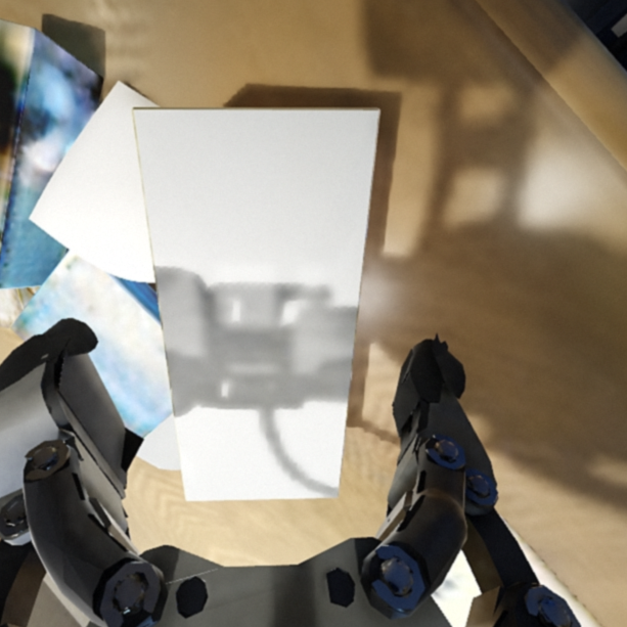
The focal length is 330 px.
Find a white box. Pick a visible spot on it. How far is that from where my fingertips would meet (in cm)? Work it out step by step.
Where the fingertips would meet: at (257, 339), depth: about 13.0 cm
White box: at (276, 258), depth: about 11.5 cm
Forward = object depth - fingertip depth = 11.5 - 13.0 = -1.5 cm
Right of the fingertips: about 0.7 cm
Down from the fingertips: about -2.9 cm
Straight-line distance = sqrt(forward^2 + right^2 + down^2) = sqrt((-1.5)^2 + 0.7^2 + (-2.9)^2) = 3.3 cm
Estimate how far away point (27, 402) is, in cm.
7.3
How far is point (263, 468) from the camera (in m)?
0.152
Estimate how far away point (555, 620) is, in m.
0.060
